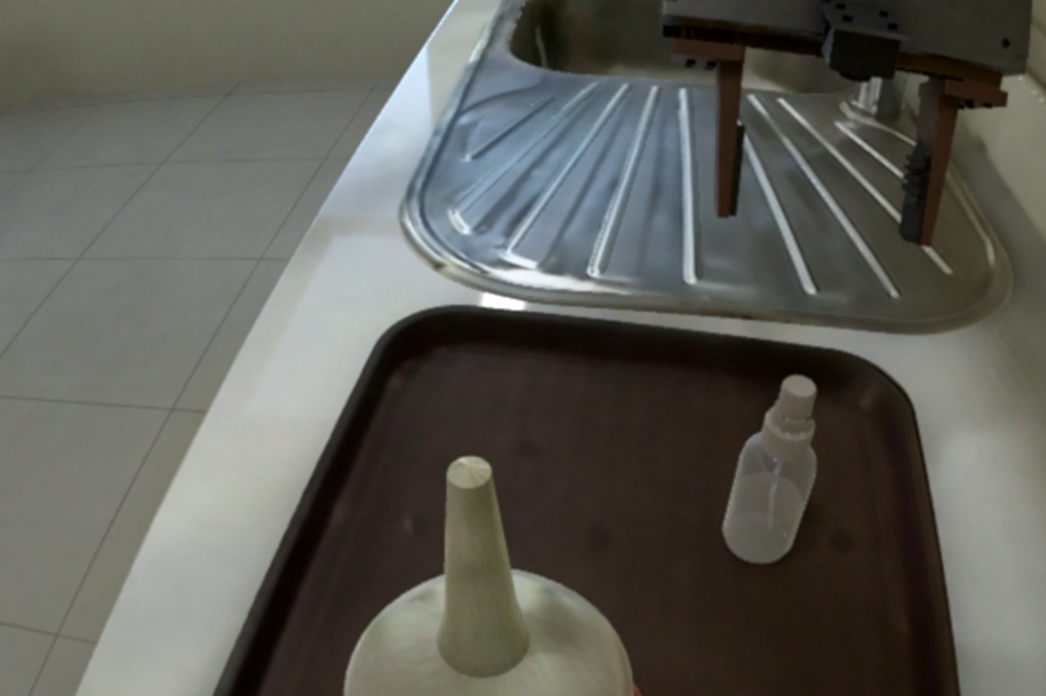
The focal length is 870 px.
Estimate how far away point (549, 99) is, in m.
0.786
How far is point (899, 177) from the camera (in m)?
0.690
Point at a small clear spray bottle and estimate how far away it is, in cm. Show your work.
Location: (752, 515)
Endpoints: (732, 490), (803, 510)
Size in pixels = √((803 − 732)² + (510 − 490)²) = 74 px
Physical size ≈ 3.3 cm
Distance = focal length × physical size ÷ size in pixels = 870 × 3.3 ÷ 74 = 38.8 cm
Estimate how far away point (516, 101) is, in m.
0.786
